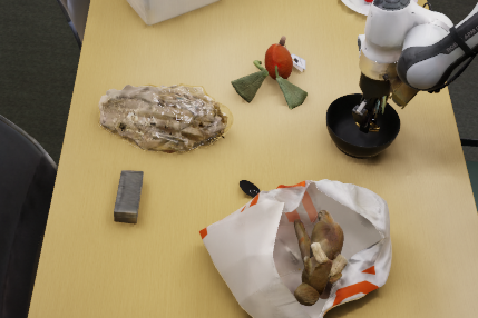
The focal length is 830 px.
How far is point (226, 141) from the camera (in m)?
1.89
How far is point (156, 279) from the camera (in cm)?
162.6
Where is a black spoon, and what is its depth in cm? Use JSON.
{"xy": [250, 188], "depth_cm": 179.5}
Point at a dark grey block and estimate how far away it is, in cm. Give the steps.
Position in the image: (125, 195)
Edge pixels: (117, 194), (140, 198)
Size in the image = √((140 - 117)² + (198 - 194)²) = 23 px
Actual size ≈ 5.0 cm
Distance from the camera = focal length × actual size / size in the image = 830 × 5.0 / 23 = 180.4 cm
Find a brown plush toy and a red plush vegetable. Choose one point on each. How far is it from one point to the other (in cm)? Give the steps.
Brown plush toy: pixel (329, 250), depth ≈ 157.2 cm
Red plush vegetable: pixel (285, 62), depth ≈ 199.1 cm
Gap across the image ≈ 41.2 cm
Depth gap = 199.1 - 157.2 = 41.9 cm
Straight-line distance = √(gap across the image² + depth gap²) = √(41.2² + 41.9²) = 58.8 cm
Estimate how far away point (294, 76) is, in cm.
205.5
